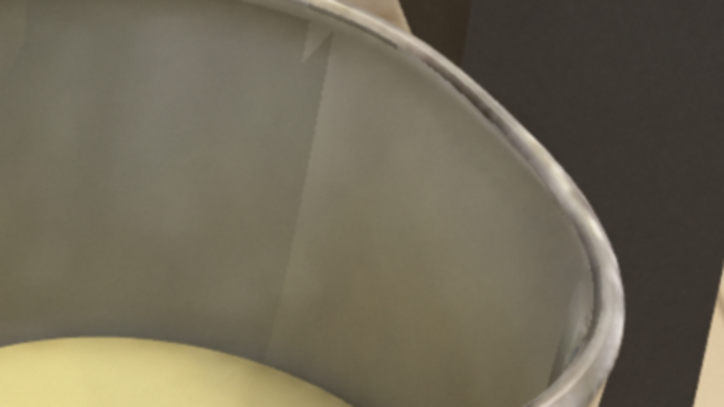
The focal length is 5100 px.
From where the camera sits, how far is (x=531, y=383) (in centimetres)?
134.1

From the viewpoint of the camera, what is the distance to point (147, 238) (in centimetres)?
140.5

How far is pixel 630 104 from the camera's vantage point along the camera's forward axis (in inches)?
84.89

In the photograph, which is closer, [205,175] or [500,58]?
[205,175]

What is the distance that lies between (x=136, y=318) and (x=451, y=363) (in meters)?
0.094

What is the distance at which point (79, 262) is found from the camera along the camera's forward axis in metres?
1.405

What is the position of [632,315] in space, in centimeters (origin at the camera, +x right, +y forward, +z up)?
(11.8, 223.1, -4.9)

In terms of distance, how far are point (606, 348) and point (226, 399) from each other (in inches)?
6.83

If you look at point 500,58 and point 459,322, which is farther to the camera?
point 500,58

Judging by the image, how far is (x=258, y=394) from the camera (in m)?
1.401

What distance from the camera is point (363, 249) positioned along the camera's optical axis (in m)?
1.389

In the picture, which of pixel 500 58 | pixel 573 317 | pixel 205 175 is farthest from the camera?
pixel 500 58

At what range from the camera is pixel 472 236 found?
1357mm

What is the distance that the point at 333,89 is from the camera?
137.5 centimetres

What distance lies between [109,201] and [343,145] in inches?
2.70

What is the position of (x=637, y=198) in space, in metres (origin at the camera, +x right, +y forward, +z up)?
(0.118, 2.190, 0.002)

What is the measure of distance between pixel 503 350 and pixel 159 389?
0.103 m
